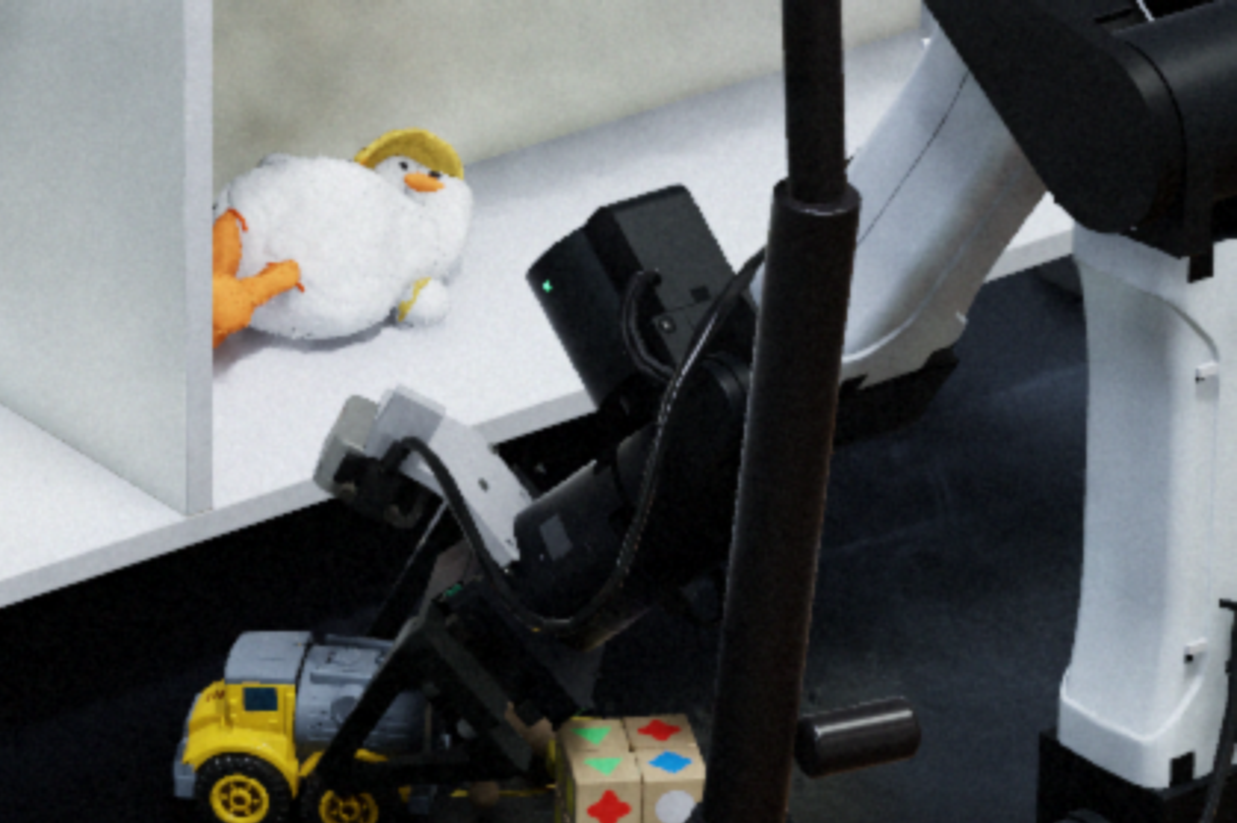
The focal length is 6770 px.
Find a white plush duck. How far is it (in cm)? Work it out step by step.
Position in the image: (284, 249)
Endpoints: (331, 159), (350, 332)
Apparent size = √((350 − 331)² + (332 − 159)²) = 174 px
Physical size ≈ 6.9 cm
Depth = focal length × physical size ÷ apparent size = 6770 × 6.9 ÷ 174 = 268.5 cm
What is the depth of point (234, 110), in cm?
278.6
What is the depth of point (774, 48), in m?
2.96
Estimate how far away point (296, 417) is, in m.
2.65
